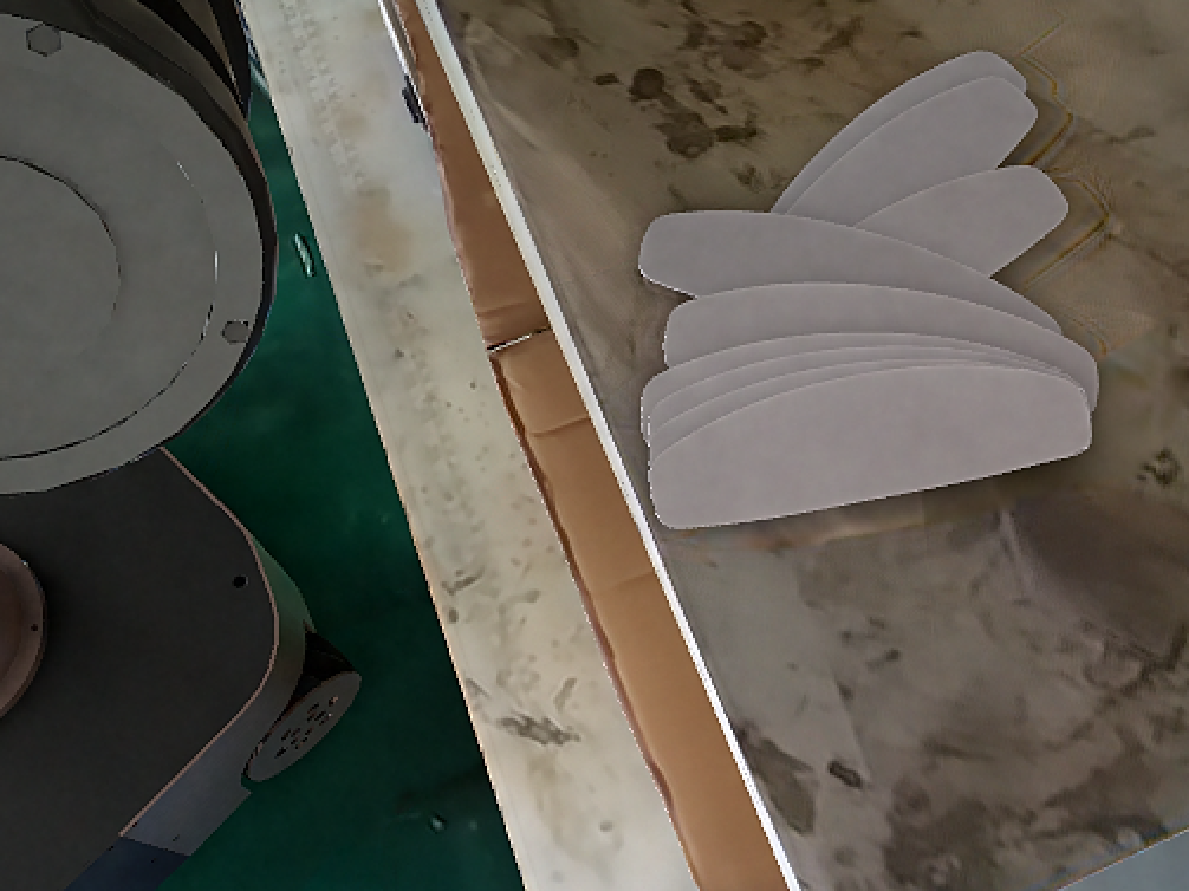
- true length of the flat grey strips @ (949, 412) (centimetres): 14.6
- the flat grey strips @ (949, 412) grasp width (centimetres): 4.1
